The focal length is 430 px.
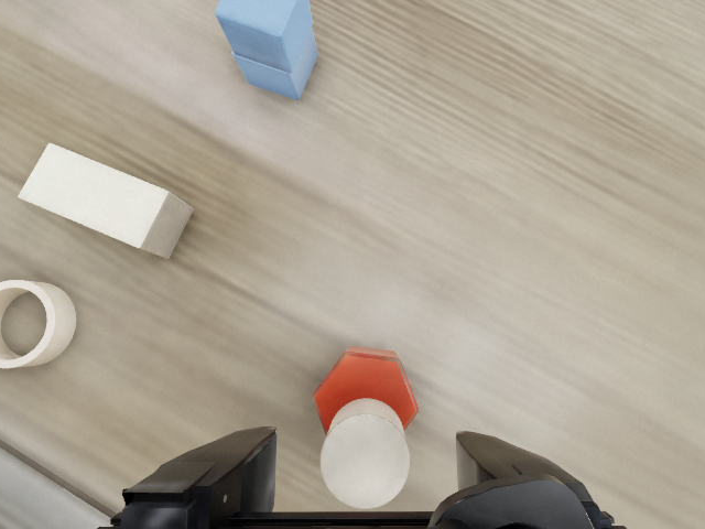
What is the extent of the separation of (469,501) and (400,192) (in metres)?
0.166

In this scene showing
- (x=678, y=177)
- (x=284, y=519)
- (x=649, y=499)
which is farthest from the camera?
(x=678, y=177)

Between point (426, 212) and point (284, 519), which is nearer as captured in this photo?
point (284, 519)

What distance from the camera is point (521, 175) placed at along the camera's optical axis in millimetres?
215

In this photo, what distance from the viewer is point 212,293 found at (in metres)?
0.214

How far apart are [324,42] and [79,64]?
0.430 feet

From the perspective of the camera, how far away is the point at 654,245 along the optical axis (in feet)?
0.680

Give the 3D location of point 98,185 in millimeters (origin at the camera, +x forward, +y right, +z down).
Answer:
(196, -113, -35)

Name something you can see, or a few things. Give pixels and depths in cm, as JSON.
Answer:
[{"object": "short cylinder", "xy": [376, 432], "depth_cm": 13.5}, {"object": "blue cube", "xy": [286, 81], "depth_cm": 20.9}, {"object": "white arch block", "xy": [53, 191], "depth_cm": 19.6}, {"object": "red hexagonal block", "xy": [387, 371], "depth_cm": 16.7}]

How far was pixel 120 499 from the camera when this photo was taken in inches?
7.99

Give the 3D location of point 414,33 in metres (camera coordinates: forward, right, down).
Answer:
(0.229, 0.034, -0.125)

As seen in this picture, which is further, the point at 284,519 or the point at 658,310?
the point at 658,310

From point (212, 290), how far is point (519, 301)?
0.152 m

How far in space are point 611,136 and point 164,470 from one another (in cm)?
24.1

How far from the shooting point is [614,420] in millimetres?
197

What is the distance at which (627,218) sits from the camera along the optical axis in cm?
21.0

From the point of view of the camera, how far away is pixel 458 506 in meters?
0.070

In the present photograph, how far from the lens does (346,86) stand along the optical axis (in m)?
0.227
